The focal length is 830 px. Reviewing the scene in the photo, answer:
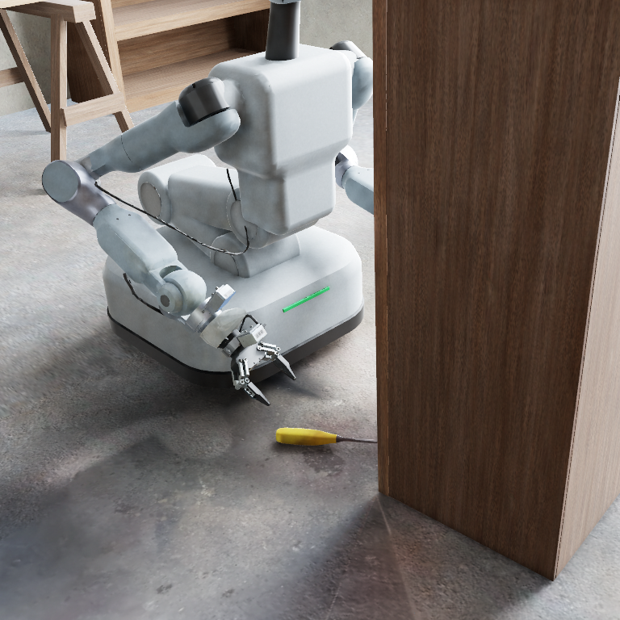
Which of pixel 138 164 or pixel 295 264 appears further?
pixel 295 264

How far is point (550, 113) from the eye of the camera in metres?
1.17

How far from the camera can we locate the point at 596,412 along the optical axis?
4.719 ft

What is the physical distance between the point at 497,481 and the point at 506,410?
163 millimetres

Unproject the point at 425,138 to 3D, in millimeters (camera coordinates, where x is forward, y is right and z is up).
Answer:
(1323, 183, 273)

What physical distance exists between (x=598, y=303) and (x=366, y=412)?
831 mm

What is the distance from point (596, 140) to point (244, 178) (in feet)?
3.08

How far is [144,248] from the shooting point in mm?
1714

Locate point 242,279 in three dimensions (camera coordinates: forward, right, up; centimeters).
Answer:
(206.7, -16.7, 7.5)

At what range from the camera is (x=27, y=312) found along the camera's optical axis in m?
2.51

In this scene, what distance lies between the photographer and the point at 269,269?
211.1cm

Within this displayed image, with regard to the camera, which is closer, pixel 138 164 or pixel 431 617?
pixel 431 617

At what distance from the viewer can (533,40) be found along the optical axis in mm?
1139

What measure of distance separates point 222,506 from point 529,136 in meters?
0.99

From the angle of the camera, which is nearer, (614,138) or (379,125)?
(614,138)

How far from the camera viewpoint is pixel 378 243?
148.0 cm

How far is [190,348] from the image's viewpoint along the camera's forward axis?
6.612 feet

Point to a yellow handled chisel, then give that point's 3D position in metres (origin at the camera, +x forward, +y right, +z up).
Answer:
(299, 437), at (1.895, -0.023, -0.291)
